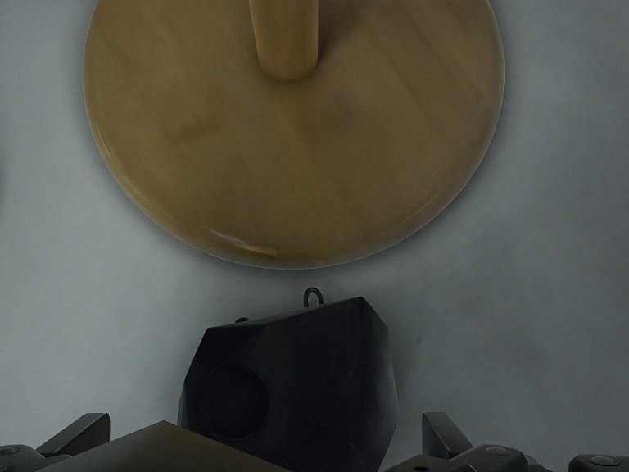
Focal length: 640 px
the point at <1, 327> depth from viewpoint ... 24cm
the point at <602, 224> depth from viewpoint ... 24cm
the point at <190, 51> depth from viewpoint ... 25cm
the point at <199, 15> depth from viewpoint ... 25cm
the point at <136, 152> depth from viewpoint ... 24cm
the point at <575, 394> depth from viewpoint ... 23cm
